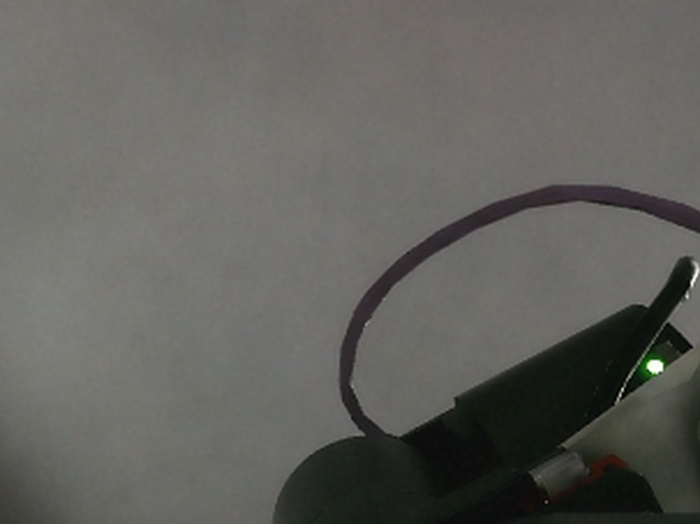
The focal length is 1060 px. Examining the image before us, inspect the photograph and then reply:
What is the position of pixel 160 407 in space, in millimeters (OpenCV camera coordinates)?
(-131, 101, 724)

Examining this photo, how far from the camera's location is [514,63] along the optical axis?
2.407ft

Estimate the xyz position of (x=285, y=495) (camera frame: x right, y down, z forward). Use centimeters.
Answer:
(-1.9, 6.7, 30.3)

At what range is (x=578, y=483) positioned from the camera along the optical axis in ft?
0.65

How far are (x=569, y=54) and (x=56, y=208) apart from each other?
357 mm

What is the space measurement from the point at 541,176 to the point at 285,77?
0.19 m

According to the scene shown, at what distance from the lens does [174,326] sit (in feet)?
2.36

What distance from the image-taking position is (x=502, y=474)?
20.7 cm

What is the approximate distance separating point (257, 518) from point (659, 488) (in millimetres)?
565

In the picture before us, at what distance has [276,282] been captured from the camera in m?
0.73

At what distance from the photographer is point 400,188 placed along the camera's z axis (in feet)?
2.40

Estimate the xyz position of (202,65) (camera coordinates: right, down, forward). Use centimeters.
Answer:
(-9.8, -13.0, 69.9)

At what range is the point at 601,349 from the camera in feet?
0.93

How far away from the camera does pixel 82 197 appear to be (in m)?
0.70

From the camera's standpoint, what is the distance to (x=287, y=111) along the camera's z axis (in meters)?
0.71
